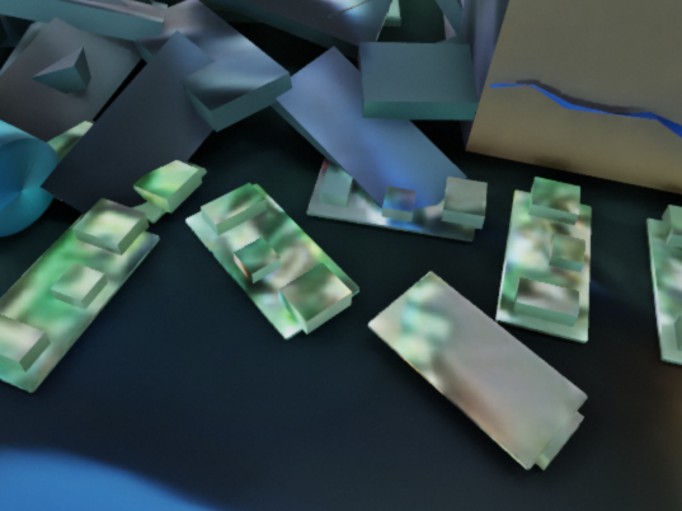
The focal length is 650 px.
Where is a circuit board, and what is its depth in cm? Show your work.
Location: (494, 366)
Edge pixels: (402, 295), (566, 440)
Size in the image = √((566 − 402)² + (440 − 295)²) = 219 px
Real size ≈ 3.2 cm
Depth = focal length × real size ÷ size in the image = 650 × 3.2 ÷ 219 = 9.5 cm
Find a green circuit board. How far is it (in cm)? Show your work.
Location: (278, 245)
Edge pixels: (239, 285), (304, 231)
Size in the image = √((304 − 239)² + (285 − 231)²) = 85 px
Real size ≈ 1.5 cm
Depth = focal length × real size ÷ size in the image = 650 × 1.5 ÷ 85 = 11.5 cm
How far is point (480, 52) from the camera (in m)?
0.128
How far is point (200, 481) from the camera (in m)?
0.087
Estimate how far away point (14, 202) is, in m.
0.108
